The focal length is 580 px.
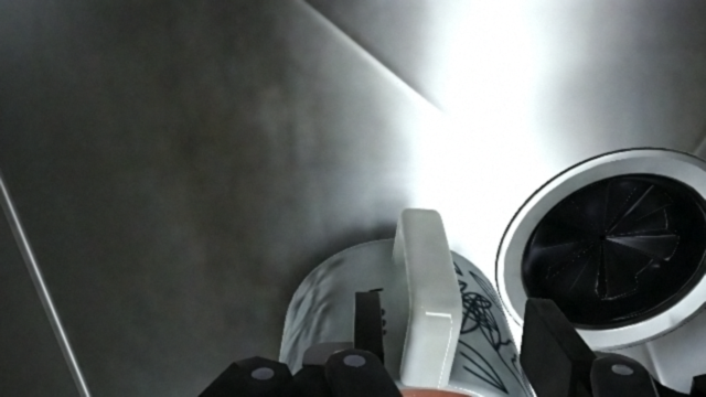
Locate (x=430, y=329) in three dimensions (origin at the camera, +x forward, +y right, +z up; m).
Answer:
(0.167, 0.022, -0.038)

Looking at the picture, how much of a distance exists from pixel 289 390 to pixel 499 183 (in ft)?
0.53

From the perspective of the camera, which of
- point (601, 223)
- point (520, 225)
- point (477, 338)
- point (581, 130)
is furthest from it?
point (601, 223)

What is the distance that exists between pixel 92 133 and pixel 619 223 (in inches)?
9.54

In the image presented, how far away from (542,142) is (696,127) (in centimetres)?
6.3

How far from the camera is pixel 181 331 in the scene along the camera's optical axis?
0.28m

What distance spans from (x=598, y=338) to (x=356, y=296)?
18.9cm

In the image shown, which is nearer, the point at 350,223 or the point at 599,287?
the point at 350,223

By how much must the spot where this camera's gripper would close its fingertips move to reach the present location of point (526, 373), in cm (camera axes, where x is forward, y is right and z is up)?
(-0.8, 2.1, -1.2)

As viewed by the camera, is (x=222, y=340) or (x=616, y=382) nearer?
(x=616, y=382)

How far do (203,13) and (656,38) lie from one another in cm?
16.9

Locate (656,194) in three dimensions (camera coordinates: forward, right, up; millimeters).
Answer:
(271, 142, 2)

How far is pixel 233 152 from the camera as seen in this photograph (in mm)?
238

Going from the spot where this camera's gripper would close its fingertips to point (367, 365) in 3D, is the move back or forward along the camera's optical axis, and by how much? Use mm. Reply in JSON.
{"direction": "back", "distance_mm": 50}

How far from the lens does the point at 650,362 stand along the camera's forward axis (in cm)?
30.4

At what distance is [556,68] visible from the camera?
22.5 centimetres

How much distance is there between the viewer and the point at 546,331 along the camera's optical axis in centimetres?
14.7

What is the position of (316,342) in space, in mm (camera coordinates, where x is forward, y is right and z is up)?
(213, -14, -53)

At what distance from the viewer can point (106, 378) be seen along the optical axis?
29.6 centimetres

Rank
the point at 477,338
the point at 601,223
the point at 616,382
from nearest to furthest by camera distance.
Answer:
the point at 616,382 → the point at 477,338 → the point at 601,223

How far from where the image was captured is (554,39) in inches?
8.61

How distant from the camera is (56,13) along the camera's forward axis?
20.9 cm

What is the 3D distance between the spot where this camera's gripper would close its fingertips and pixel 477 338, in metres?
0.04

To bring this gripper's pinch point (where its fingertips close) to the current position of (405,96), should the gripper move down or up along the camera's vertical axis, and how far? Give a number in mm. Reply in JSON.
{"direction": "up", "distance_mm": 77}

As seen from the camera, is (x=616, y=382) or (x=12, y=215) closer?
(x=616, y=382)

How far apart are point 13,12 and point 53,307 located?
13.6cm

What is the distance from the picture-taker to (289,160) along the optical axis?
0.24 meters
